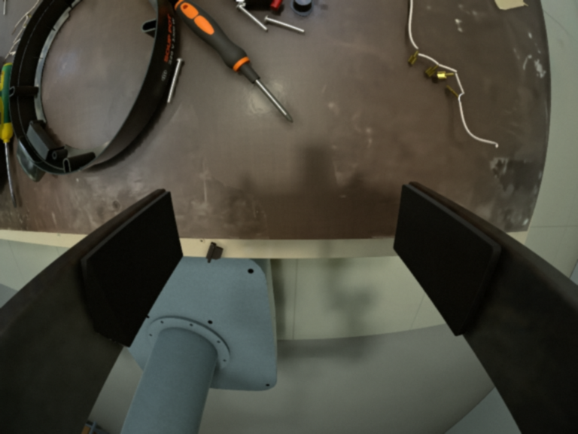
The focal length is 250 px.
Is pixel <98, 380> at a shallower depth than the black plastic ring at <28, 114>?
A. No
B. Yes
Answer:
B
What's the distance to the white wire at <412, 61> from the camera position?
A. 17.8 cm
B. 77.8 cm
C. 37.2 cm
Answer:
A
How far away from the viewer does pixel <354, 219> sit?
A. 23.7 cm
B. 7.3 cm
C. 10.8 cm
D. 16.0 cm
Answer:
A
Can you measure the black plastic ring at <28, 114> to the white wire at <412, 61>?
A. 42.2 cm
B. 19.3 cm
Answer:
A
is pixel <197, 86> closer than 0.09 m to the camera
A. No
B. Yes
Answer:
A
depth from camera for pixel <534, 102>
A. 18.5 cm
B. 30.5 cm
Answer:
A
